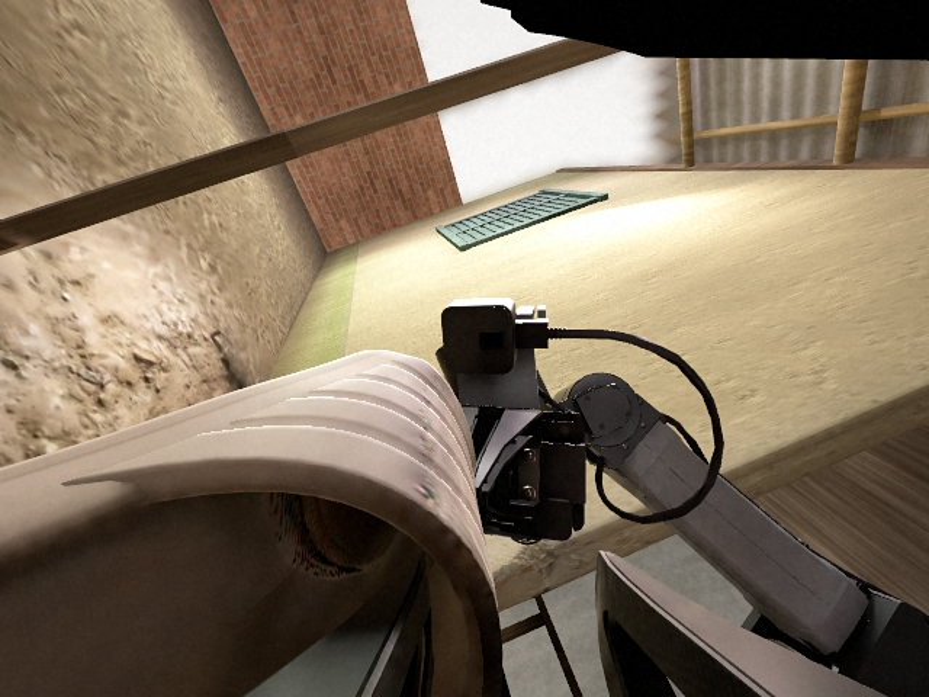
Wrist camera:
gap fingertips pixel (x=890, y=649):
32.5 cm
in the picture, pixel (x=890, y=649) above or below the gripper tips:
below
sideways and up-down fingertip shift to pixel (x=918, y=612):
right by 29.4 cm, down by 14.5 cm
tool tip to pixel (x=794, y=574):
30.2 cm
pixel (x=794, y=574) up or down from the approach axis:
down
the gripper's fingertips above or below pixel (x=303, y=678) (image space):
above
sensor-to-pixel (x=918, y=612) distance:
25.2 cm
